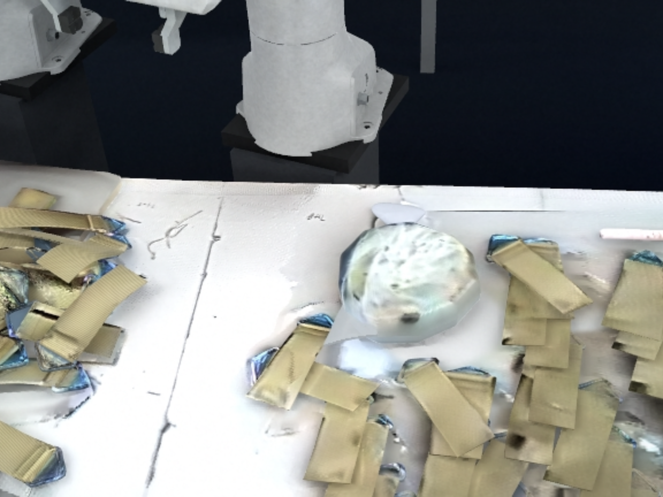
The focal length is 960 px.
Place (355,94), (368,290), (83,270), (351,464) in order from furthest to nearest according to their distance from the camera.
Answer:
(355,94)
(83,270)
(368,290)
(351,464)

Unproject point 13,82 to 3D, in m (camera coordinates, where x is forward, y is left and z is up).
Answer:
(1.301, 0.424, 0.222)

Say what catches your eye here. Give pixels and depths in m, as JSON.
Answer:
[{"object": "tan webbing strap", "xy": [82, 331], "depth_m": 0.926}]

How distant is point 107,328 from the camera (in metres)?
0.96

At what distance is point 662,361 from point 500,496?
221 millimetres

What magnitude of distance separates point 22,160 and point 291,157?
439 millimetres

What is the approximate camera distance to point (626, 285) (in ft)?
3.16

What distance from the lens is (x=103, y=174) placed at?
113.9cm

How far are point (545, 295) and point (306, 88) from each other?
14.53 inches

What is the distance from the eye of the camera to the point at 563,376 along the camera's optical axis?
0.88 meters

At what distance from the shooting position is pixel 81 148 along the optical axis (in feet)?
4.76

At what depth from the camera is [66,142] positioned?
141.4cm

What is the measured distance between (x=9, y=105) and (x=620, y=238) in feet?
2.68

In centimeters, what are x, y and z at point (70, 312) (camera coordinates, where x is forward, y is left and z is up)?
(93.8, 25.1, -6.1)

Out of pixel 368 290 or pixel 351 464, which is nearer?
pixel 351 464

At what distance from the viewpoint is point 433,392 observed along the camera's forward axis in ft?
2.85

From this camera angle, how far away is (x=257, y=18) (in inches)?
42.25
